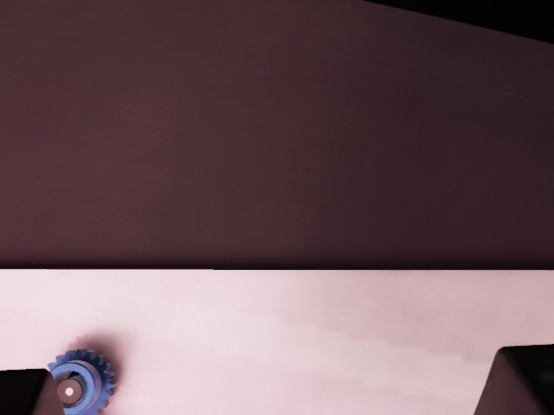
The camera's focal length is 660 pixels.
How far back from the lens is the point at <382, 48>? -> approximately 25.0 centimeters
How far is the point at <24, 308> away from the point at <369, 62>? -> approximately 15.1 centimeters
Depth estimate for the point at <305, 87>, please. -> approximately 24.4 centimeters
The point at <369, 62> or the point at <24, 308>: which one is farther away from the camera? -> the point at <369, 62>
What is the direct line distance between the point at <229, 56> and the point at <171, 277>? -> approximately 8.5 centimeters
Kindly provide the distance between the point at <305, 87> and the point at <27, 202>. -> approximately 10.8 centimeters
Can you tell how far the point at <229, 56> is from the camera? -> approximately 24.3 centimeters
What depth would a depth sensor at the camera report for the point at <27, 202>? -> approximately 22.6 centimeters
